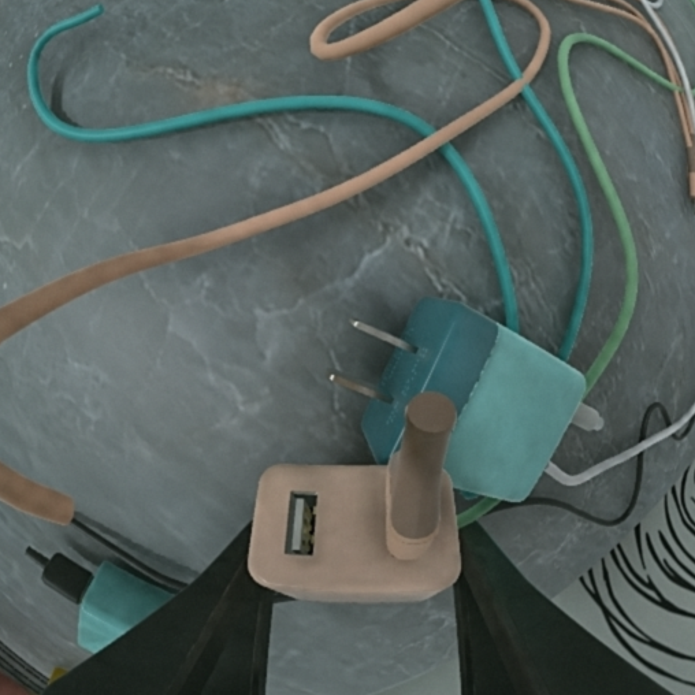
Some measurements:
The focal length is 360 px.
Judging by depth only, is point <51, 438> nearer to the viewer than the orange-tan cable located at <149, 257>?

no

Judging by depth only, is the orange-tan plug located at <375, 542> nearer to the viewer than the black cable located at <538, 501>?

yes

Judging by depth only, is the teal plug located at <519, 435> nearer to the viewer than point <630, 424>?

yes

Judging by depth only, is point <205, 338> nearer to the viewer than point <342, 647>?

yes

From the camera, how far is the green cable located at <620, 331>? Reply in plain English.

The range from the camera to the green cable located at <620, 331> is 7.9 cm.

